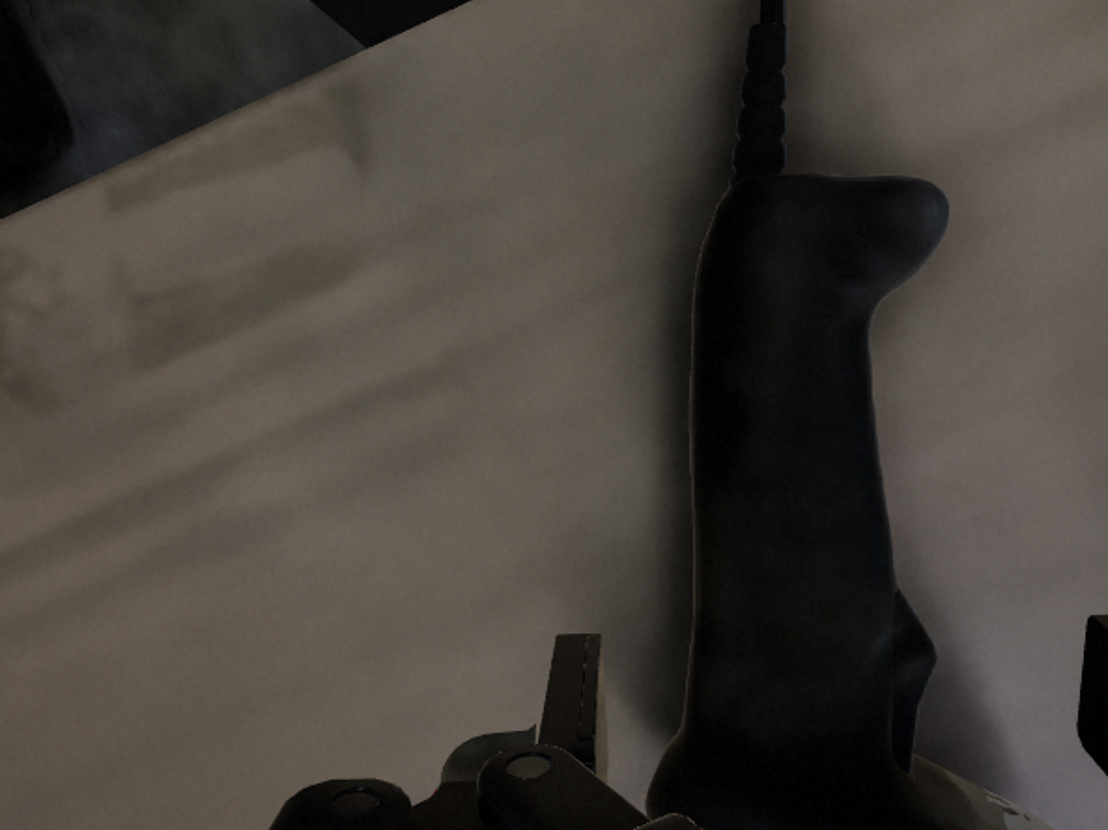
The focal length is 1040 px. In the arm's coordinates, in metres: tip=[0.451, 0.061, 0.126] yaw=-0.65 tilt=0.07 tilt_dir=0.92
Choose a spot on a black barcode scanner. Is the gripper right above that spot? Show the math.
Black barcode scanner: at (796, 746)
Going straight down, the gripper lands at: (795, 591)
Gap right in the picture ≈ -0.001 m
Gap up in the picture ≈ -0.031 m
Picture right, in the arm's axes = (cos(yaw), sin(yaw)) = (cos(-0.65), sin(-0.65)) = (0.796, -0.605)
Picture up, in the arm's axes = (-sin(yaw), cos(yaw)) = (0.605, 0.796)
Move = gap right * picture right + gap up * picture up = -0.001 * (0.796, -0.605) + (-0.031) * (0.605, 0.796) = (-0.020, -0.024) m
Goal = tip + move = (0.451, 0.061) + (-0.020, -0.024) = (0.431, 0.037) m
Length of the move = sqrt((-0.020)^2 + (-0.024)^2) = 0.031 m
Lined up (within 0.02 m)? 0.031 >= 0.02, so no
